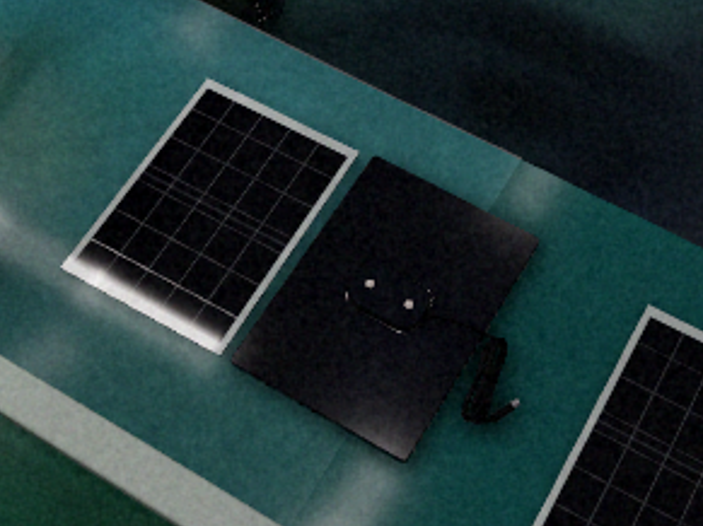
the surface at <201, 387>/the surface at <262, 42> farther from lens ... The surface at <262, 42>
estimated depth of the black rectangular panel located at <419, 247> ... 88 centimeters
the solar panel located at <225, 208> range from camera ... 90 centimeters
